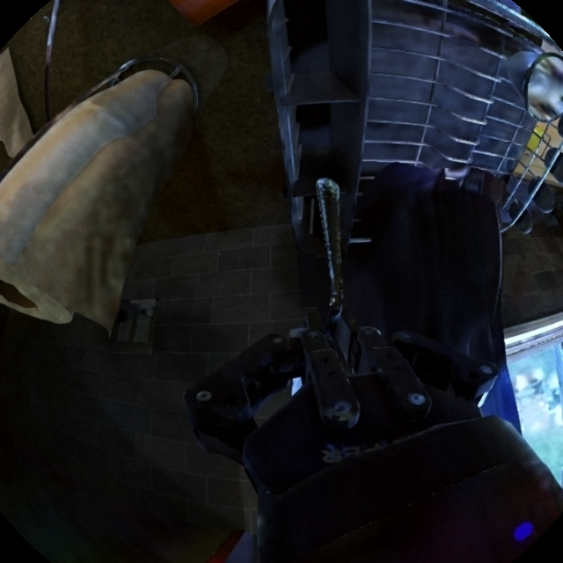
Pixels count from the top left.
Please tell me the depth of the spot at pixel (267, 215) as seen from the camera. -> 17.8 inches.
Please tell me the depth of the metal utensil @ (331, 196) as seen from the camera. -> 6.4 inches.
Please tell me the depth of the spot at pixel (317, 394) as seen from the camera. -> 3.1 inches.
